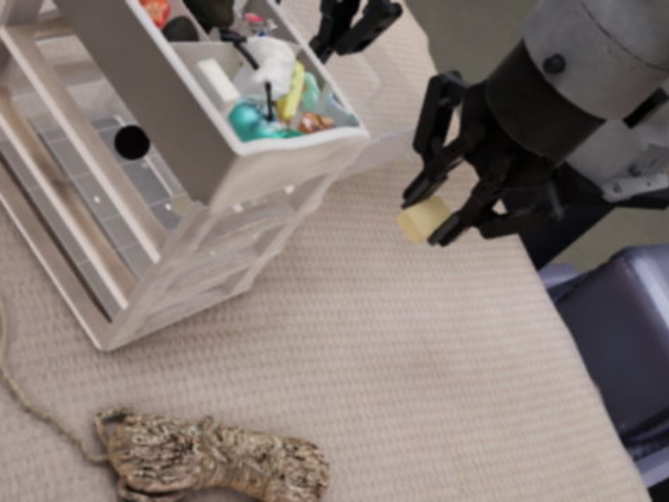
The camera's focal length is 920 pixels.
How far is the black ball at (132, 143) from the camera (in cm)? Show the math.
Actual size: about 2.6 cm
Edge pixels: (132, 125), (132, 160)
Size in the image = 160 - 125 = 35 px
Depth = focal length * actual size / size in the image = 920 * 2.6 / 35 = 68.3 cm
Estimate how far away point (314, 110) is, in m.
0.662
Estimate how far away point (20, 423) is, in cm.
63.1
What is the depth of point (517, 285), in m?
1.007
